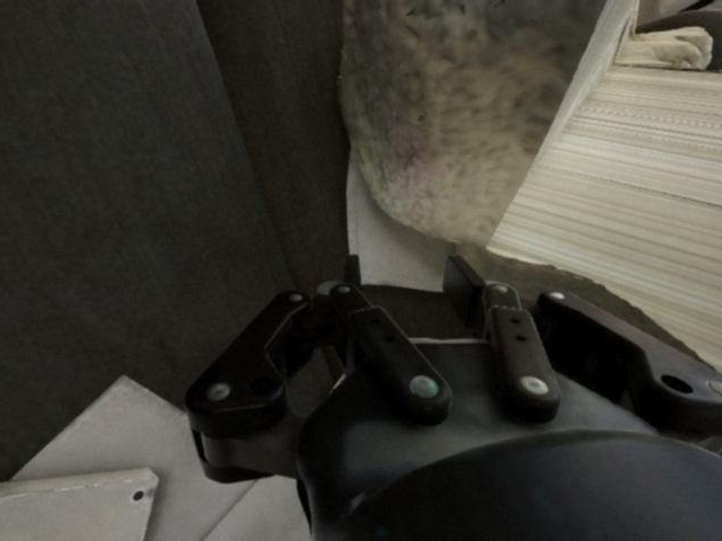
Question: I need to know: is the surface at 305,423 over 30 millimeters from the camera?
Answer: Yes

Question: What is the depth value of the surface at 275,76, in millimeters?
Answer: Around 231 millimeters

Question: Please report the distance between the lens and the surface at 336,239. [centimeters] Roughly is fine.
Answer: Around 27 centimeters

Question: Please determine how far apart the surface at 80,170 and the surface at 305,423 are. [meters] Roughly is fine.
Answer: Around 0.17 meters

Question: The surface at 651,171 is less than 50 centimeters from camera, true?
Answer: Yes

